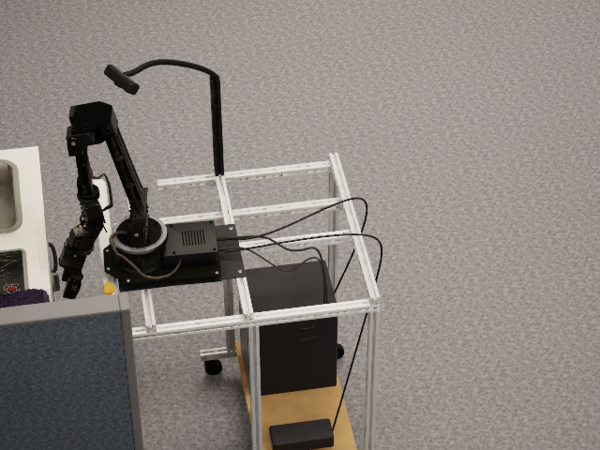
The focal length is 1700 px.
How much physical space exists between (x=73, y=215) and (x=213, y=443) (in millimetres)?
897

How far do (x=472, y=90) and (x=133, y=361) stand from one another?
2085mm

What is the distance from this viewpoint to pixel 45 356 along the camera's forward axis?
121.57 inches

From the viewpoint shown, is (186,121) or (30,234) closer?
(30,234)

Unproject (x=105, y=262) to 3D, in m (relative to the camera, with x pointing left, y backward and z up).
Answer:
(0.394, -3.439, -0.077)

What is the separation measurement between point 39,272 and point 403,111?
169.6 centimetres

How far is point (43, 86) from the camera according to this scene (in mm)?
4963

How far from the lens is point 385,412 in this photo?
402.0 cm

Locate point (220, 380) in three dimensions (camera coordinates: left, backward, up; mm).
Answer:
(191, -4097, -375)

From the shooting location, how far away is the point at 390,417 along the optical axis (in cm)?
400.6

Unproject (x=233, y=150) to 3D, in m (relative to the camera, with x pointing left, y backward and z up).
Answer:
(0.185, -4.743, 0.208)

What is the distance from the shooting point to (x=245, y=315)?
337.4 cm

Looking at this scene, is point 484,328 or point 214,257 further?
point 484,328

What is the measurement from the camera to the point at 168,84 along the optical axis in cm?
496.7

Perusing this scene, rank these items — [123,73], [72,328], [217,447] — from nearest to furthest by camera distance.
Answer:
[72,328], [123,73], [217,447]

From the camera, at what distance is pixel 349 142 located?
4.76 meters

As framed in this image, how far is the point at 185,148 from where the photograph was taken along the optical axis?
186.99 inches

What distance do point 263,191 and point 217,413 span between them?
80.7cm

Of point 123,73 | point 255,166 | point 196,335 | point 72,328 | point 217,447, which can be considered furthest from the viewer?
point 255,166

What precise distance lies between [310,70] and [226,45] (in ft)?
0.93

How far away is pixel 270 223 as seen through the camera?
14.815 feet

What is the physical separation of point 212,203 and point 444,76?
870 millimetres
